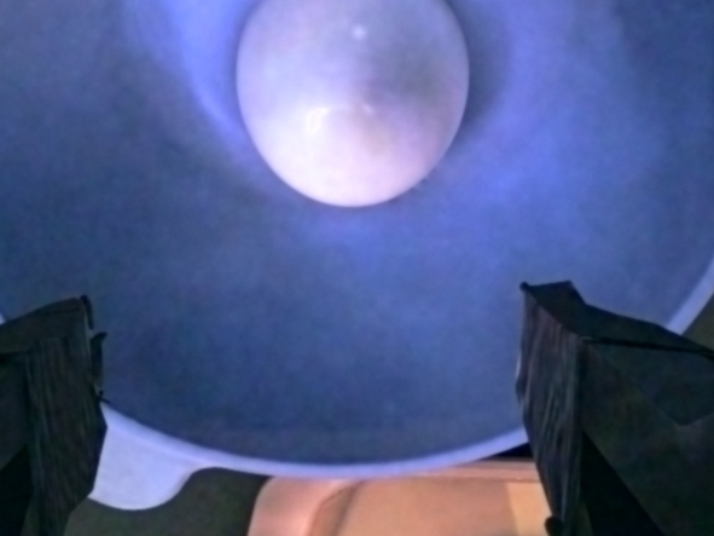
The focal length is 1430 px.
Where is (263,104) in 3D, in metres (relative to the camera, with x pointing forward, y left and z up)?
(0.226, 0.015, 0.026)

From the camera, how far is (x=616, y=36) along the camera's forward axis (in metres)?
0.237

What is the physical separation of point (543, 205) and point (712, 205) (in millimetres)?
43

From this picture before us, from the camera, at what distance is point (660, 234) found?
22.8cm

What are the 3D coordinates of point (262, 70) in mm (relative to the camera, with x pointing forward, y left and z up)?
(227, 15, 31)

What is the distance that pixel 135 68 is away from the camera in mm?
247

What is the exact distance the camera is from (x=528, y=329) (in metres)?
0.167

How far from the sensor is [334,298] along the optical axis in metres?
0.259

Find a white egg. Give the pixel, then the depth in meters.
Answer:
[367,126], 0.220 meters

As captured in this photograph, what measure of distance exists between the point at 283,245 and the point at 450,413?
0.154 feet

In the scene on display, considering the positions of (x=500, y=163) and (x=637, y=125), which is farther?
(x=500, y=163)

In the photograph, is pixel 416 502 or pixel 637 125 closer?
pixel 637 125

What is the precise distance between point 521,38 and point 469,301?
47 mm

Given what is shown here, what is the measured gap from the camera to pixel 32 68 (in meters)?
0.232

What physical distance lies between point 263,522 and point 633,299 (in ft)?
0.340

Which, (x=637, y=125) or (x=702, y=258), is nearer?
(x=702, y=258)

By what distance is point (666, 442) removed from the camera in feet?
0.403

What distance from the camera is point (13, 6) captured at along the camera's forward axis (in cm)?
22.2
